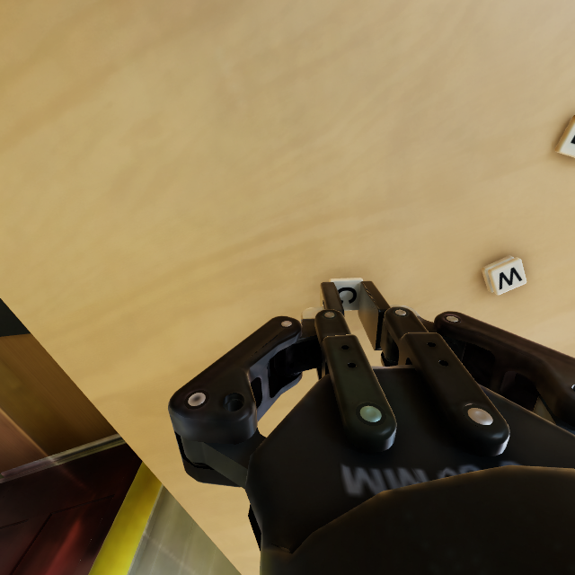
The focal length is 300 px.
Prompt: Report the point-to-point distance between the surface at (298, 331) and the yellow post located at (128, 538). Roughly is fine.
Response: 0.71 m

Prompt: camera to the yellow post located at (128, 538) distance pls
Roughly is fine.
Response: 0.57 m

Prompt: Compute the norm of the vector from the surface at (57, 420) to the surface at (526, 453). Roughly is fine.
Response: 1.63 m

Prompt: distance camera the surface at (298, 331)
Roughly is fine.
Response: 0.12 m

Prompt: depth from camera for the surface at (207, 502)
Roughly is fine.
Response: 0.29 m

Prompt: Say whether the surface at (327, 286) sits closer to the lens than the surface at (526, 453) does.
Response: No

Prompt: Is the surface at (236, 243) farther from the camera than the surface at (112, 495), or is it the other way around?
Response: The surface at (112, 495)

